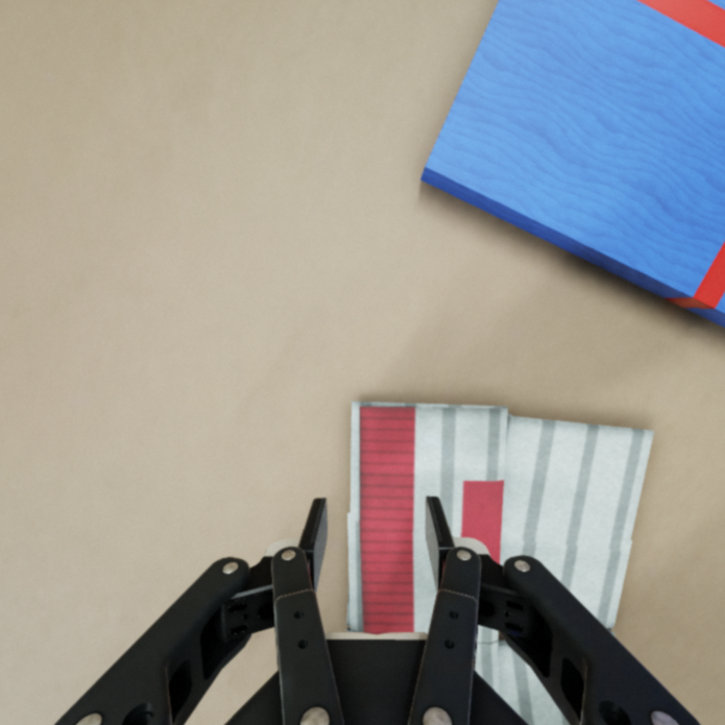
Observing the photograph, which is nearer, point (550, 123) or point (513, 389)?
point (550, 123)

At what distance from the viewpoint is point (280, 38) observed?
0.190 m

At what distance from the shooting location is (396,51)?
18.9 cm

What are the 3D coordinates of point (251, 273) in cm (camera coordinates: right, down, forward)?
(-6.3, -5.2, 21.2)

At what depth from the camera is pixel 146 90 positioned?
197 mm

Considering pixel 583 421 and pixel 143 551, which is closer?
pixel 583 421

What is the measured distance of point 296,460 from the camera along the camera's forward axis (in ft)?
0.756

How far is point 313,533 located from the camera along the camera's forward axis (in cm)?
14.7

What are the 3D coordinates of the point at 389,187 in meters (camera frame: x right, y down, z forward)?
(0.016, -0.099, 0.201)

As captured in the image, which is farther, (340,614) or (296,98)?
(340,614)

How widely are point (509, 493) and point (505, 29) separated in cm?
24.4

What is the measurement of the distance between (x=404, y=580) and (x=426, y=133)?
0.860 ft

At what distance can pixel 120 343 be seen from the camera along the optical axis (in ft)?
0.728

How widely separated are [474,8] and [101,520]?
370 millimetres

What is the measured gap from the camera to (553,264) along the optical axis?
0.204 meters

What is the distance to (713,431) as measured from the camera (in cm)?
21.7

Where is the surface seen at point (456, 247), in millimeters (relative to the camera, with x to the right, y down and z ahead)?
(55, -66, 205)

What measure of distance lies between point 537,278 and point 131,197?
0.236 metres

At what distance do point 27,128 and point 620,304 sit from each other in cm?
34.8

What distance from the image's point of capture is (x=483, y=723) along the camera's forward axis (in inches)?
3.20

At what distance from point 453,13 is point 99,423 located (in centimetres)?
30.8
